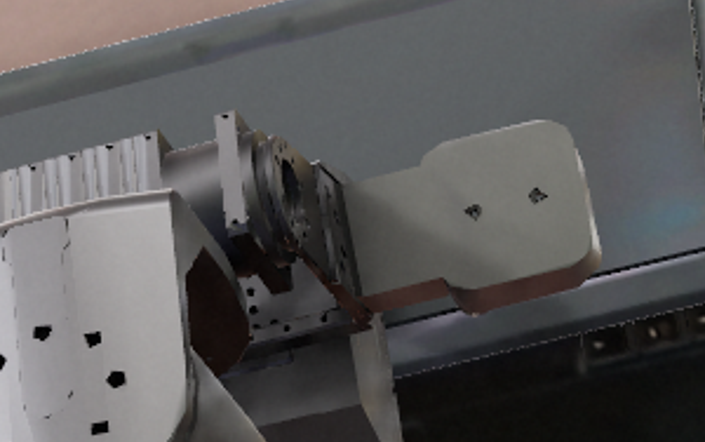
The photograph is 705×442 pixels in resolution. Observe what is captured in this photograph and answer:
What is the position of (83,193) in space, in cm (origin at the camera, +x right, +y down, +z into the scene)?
(-7.8, -0.8, 125.7)

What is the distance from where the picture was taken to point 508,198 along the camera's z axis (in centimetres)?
129.7

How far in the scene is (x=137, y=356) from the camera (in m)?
1.164

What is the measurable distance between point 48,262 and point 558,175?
7.31 inches

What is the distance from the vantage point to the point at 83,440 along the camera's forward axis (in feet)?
3.787

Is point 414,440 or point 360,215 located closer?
point 360,215

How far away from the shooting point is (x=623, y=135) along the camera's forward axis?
4.986 feet

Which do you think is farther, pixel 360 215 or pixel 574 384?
pixel 574 384

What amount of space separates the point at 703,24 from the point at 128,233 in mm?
429

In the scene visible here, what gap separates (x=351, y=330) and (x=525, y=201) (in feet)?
0.223

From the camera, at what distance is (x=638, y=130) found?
59.82 inches

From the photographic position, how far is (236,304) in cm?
123.9

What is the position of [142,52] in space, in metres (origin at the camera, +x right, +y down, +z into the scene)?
(-0.081, -0.065, 1.661)

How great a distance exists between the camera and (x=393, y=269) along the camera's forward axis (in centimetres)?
129.7

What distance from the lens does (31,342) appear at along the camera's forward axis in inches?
46.21

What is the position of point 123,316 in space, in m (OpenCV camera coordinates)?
(-0.062, 0.026, 1.171)

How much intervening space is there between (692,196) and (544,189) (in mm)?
193

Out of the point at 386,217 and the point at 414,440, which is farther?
the point at 414,440

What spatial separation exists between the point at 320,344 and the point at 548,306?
0.157 meters

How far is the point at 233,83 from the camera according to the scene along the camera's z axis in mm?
1621

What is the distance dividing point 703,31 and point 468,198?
28.1 centimetres
